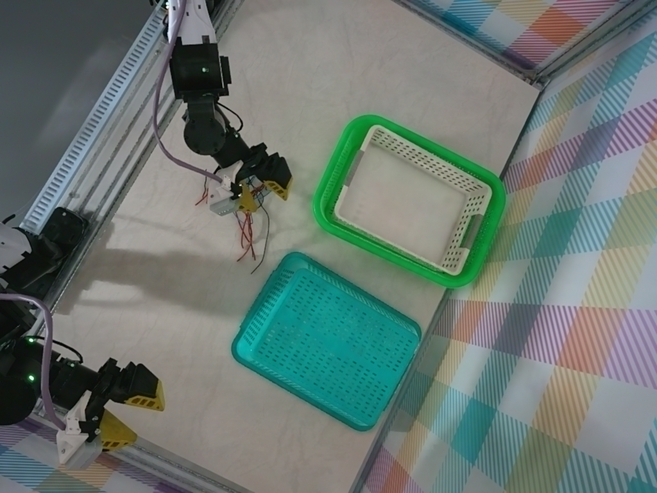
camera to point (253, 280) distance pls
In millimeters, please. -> 1016 mm
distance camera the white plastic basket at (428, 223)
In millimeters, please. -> 1064 mm
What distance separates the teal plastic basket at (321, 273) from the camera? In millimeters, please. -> 995 mm
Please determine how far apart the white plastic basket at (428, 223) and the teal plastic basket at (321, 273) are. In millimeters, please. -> 269 mm
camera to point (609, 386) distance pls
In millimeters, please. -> 539 mm
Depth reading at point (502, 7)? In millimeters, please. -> 1066 mm
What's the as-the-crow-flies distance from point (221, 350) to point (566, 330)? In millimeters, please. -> 652 mm
